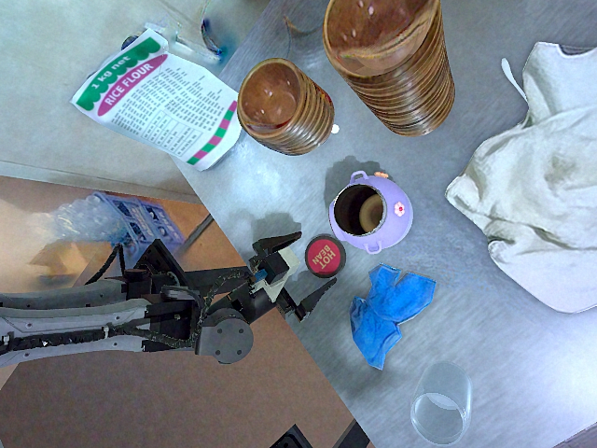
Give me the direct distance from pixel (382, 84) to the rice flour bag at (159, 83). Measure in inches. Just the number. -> 16.0
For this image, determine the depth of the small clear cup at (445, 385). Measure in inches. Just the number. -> 18.0
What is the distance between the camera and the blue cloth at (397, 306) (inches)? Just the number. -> 22.7
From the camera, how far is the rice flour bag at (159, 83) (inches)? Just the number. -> 24.3
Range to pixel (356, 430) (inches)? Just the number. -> 31.3
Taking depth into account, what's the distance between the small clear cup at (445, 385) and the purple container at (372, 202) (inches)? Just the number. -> 11.0
